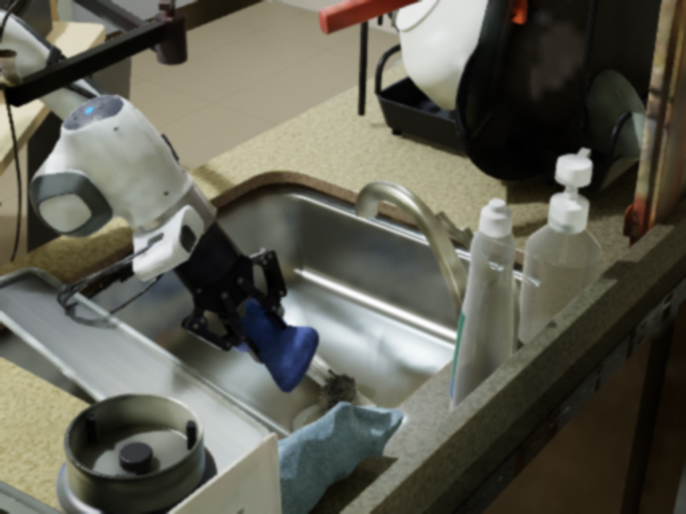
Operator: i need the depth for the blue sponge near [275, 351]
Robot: 4.7 ft
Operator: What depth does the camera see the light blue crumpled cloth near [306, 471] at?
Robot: 3.6 ft
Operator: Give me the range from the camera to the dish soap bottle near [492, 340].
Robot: 3.8 ft
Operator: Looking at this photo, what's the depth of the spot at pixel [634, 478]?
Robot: 5.9 ft
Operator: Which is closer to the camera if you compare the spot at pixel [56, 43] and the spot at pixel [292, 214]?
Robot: The spot at pixel [292, 214]
